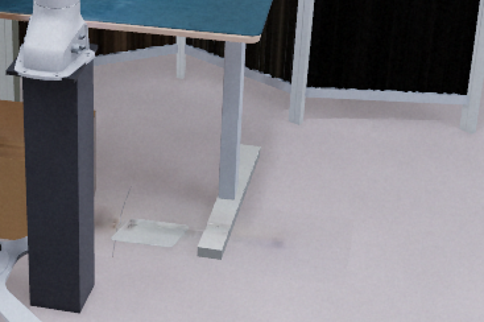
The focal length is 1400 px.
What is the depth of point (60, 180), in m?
3.54
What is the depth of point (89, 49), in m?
3.44
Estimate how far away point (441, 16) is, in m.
4.49
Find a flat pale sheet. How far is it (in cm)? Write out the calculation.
Location: (170, 235)
Edge pixels: (120, 228), (180, 236)
Span in pixels = sqrt((180 - 120)^2 + (236 - 228)^2) = 61 px
Real span: about 17.8 cm
Depth = focal length * real span / span in pixels = 1400 * 17.8 / 61 = 408.5 cm
